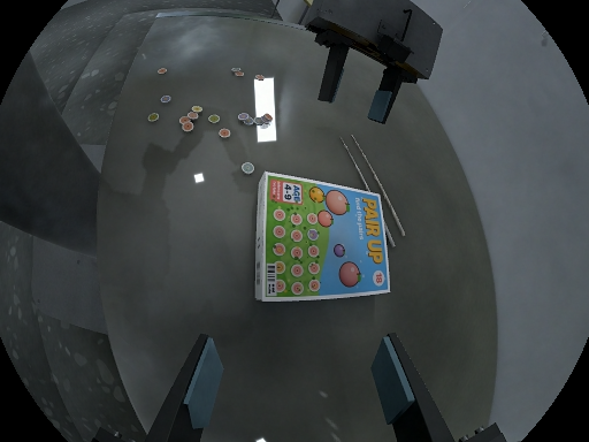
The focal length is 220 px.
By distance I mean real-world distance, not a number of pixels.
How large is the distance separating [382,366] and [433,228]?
1.414ft

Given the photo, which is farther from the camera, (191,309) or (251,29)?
(251,29)

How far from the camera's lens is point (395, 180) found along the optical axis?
408 mm

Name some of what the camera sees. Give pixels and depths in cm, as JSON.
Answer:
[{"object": "colourful game box", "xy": [297, 248], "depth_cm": 24.7}]

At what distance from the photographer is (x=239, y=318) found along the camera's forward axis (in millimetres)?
233

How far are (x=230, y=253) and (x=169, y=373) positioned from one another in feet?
0.56

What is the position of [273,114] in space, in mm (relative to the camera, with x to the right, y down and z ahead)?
(-36, -181, 339)

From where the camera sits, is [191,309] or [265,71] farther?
[265,71]

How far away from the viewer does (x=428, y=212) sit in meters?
0.43

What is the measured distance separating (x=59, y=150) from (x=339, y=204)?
36.4cm

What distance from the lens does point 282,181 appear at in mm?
265

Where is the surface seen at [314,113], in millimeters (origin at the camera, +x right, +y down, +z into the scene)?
(38, -204, 377)

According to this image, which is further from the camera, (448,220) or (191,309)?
(448,220)

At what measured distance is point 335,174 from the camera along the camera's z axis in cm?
34.8

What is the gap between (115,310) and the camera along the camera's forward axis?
17.7 centimetres

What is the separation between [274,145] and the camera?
32.0cm

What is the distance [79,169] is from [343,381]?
1.541 feet

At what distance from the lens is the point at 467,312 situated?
0.41m
